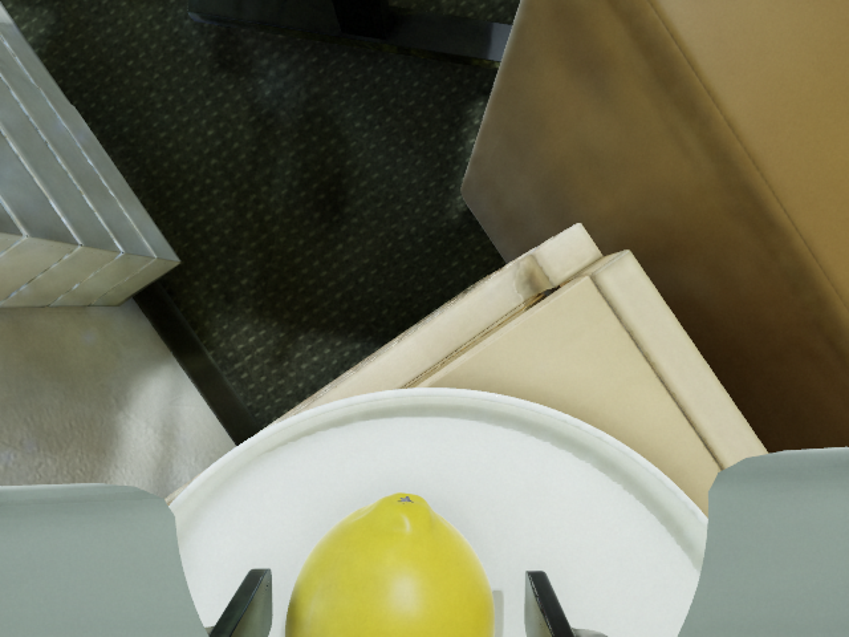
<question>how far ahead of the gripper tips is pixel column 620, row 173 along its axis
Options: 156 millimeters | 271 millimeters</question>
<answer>156 millimeters</answer>
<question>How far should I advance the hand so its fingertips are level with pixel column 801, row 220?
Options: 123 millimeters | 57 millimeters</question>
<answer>57 millimeters</answer>
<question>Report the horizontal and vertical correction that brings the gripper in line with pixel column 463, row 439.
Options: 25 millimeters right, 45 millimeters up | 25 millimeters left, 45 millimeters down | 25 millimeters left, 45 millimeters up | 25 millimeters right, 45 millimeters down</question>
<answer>25 millimeters right, 45 millimeters up</answer>
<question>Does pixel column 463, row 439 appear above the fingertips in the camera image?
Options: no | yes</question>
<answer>yes</answer>
